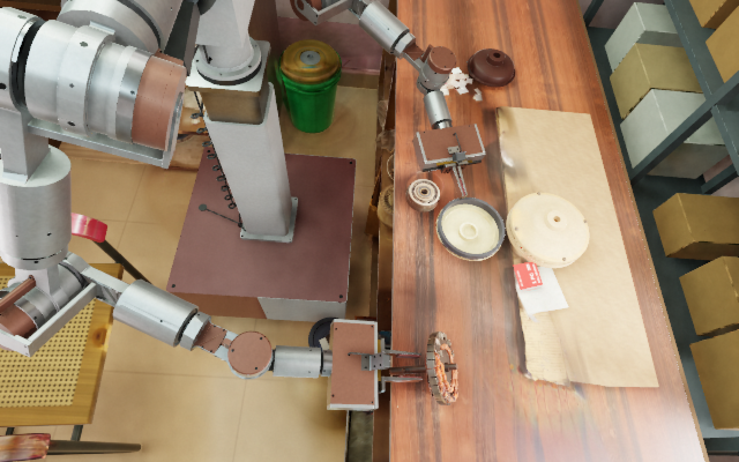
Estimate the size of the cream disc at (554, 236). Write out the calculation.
True size ≈ 18.1 cm
Edge pixels: (518, 200), (577, 259)
Size in pixels = √((577 - 518)² + (259 - 200)²) = 83 px
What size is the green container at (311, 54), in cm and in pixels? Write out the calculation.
True size ≈ 24.9 cm
Edge pixels: (280, 61), (340, 61)
Size in pixels = 340 - 280 = 60 px
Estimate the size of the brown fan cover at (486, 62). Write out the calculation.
True size ≈ 13.3 cm
Edge pixels: (475, 51), (507, 84)
Size in pixels = √((507 - 475)² + (84 - 51)²) = 46 px
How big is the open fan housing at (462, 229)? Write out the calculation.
True size ≈ 15.7 cm
Edge pixels: (436, 229), (504, 229)
Size in pixels = 504 - 436 = 68 px
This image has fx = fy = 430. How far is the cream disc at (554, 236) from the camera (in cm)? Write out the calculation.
Depth = focal length × true size / size in pixels = 430 × 18.1 / 83 = 93.8 cm
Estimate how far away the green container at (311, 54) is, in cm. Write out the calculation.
Depth = focal length × true size / size in pixels = 430 × 24.9 / 60 = 178.4 cm
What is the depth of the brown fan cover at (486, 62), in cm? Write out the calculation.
Depth = focal length × true size / size in pixels = 430 × 13.3 / 46 = 124.3 cm
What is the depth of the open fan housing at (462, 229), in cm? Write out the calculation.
Depth = focal length × true size / size in pixels = 430 × 15.7 / 68 = 99.3 cm
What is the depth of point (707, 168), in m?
1.473
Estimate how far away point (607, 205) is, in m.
1.075
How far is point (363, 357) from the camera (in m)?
0.769
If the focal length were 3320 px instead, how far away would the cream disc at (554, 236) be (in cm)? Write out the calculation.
Depth = focal length × true size / size in pixels = 3320 × 18.1 / 83 = 724.0 cm
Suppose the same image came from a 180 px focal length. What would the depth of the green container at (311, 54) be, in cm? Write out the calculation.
Depth = focal length × true size / size in pixels = 180 × 24.9 / 60 = 74.7 cm
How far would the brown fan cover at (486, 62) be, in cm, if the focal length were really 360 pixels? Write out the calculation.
Depth = focal length × true size / size in pixels = 360 × 13.3 / 46 = 104.1 cm
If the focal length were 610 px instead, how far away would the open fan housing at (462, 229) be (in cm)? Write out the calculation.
Depth = focal length × true size / size in pixels = 610 × 15.7 / 68 = 140.8 cm
